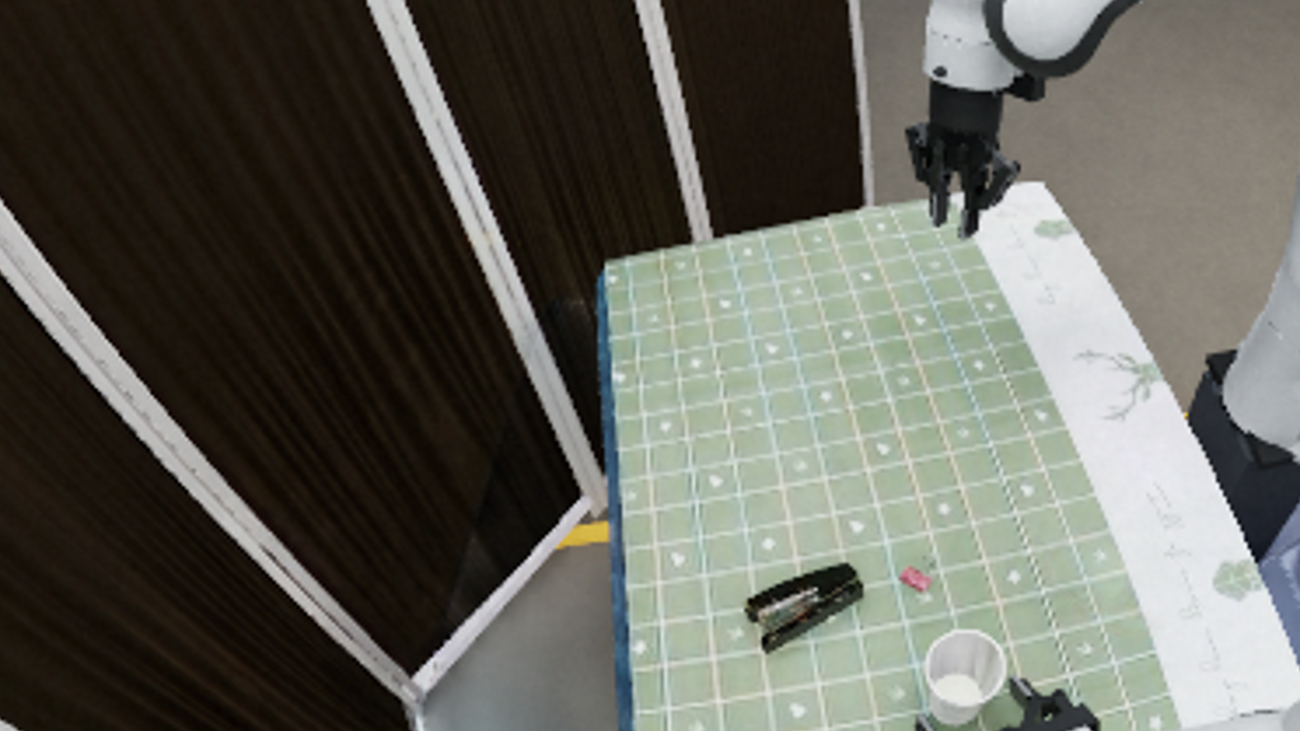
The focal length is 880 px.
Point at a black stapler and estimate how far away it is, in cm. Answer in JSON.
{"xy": [798, 617], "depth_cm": 82.3}
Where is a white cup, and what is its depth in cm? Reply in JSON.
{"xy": [976, 659], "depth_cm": 72.8}
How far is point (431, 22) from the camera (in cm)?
113.4
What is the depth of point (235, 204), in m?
1.031
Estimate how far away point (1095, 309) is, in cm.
100.4
